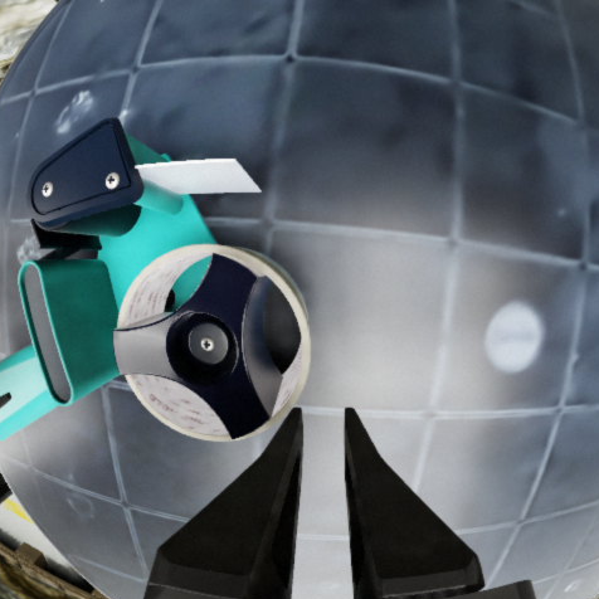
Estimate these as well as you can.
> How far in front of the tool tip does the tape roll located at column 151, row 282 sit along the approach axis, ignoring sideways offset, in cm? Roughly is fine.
Estimated 4 centimeters.
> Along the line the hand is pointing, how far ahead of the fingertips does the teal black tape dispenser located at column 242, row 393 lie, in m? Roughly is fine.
Looks like 0.01 meters.
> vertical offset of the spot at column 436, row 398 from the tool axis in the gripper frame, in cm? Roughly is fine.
The TCP, moving up or down in the gripper's frame to center on the spot at column 436, row 398, needs to go 5 centimeters down.
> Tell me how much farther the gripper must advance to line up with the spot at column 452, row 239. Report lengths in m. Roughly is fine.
The spot at column 452, row 239 is 0.09 meters ahead.
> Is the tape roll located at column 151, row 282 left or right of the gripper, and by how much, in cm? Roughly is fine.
8 centimeters left, approximately.
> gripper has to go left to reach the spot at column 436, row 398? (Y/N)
N.
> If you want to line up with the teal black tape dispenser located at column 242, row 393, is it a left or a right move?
Left for the teal black tape dispenser located at column 242, row 393.
